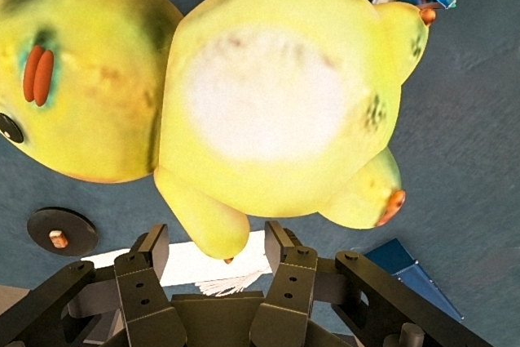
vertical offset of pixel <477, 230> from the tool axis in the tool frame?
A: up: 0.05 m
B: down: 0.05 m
B
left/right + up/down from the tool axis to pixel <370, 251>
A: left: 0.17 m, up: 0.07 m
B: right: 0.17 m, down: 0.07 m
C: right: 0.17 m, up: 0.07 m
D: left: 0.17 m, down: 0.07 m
B
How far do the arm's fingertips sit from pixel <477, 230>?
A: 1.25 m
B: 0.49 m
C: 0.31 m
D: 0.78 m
C
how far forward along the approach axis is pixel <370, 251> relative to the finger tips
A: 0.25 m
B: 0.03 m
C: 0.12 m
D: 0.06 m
C
